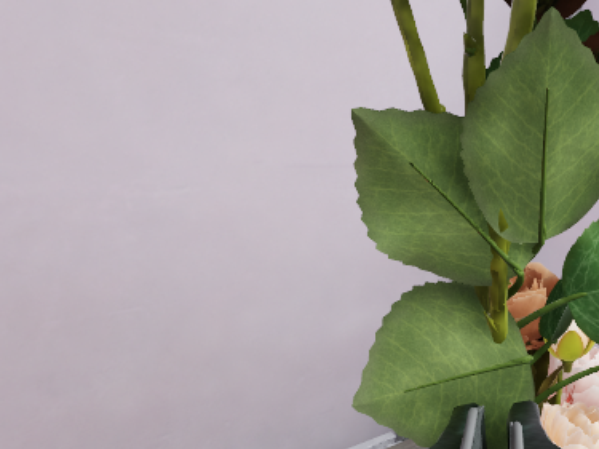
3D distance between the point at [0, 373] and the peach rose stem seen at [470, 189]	52 cm
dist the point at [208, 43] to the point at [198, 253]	16 cm
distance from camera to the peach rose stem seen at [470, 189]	12 cm
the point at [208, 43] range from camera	54 cm
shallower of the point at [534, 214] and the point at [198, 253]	The point at [534, 214]
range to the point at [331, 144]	64 cm
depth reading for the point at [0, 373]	57 cm
